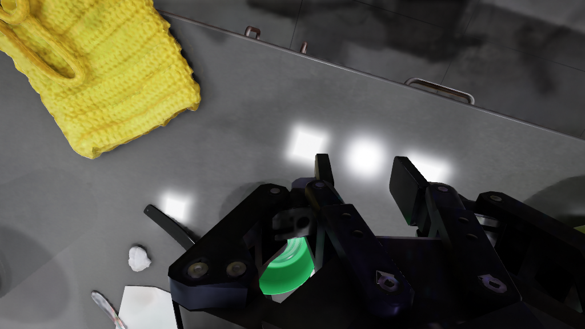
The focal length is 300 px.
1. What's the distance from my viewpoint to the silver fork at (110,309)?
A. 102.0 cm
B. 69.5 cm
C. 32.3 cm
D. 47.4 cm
D
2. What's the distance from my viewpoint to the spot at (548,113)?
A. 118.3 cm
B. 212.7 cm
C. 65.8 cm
A
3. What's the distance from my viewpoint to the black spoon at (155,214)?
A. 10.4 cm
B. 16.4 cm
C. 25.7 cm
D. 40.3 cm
D
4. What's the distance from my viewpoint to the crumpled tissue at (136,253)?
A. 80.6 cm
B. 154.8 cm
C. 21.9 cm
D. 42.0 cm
D
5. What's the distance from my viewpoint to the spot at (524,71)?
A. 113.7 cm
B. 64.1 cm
A
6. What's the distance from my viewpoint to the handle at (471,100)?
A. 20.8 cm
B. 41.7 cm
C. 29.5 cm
B
